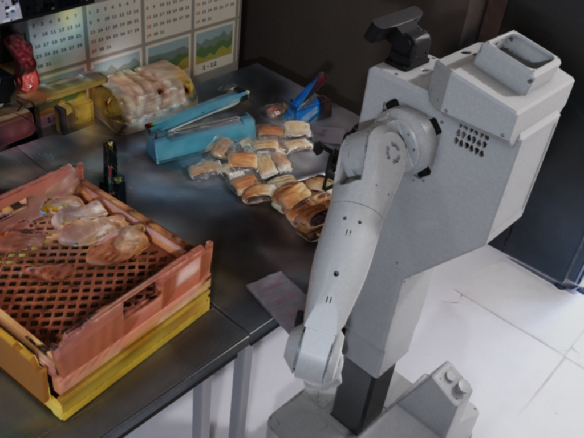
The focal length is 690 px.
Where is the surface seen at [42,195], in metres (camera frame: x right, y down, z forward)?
(-0.700, -0.066, 1.924)

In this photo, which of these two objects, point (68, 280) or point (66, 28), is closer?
point (68, 280)

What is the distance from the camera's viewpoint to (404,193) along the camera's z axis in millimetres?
1599

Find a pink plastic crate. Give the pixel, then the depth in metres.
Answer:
[102,333], 1.566 metres

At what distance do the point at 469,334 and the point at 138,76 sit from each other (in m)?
1.728

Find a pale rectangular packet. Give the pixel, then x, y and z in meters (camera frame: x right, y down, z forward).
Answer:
(279, 294), at (-0.035, 0.218, 1.982)

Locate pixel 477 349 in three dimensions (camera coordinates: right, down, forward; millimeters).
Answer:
(776, 544, 2867)

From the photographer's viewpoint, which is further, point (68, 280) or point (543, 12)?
point (543, 12)

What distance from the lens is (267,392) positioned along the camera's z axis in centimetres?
257.9

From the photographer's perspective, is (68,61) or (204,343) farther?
(68,61)

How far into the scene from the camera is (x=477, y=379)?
8.976 feet

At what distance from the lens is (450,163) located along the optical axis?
147.7cm

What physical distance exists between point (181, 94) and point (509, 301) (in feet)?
5.653

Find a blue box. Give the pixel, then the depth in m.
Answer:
[303,108], 2.763 m

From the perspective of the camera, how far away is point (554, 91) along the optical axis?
1.384 m

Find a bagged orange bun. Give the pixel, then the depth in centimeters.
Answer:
[236,183], 236.0 centimeters

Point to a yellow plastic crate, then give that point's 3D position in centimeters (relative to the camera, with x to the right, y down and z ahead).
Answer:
(19, 367), at (-62.0, 33.8, 156.2)

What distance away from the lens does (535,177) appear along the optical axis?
1.540m

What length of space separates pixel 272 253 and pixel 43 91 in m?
1.007

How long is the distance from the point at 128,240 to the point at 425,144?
83.5 cm

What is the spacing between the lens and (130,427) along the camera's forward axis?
1.629 meters

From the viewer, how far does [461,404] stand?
1852 mm
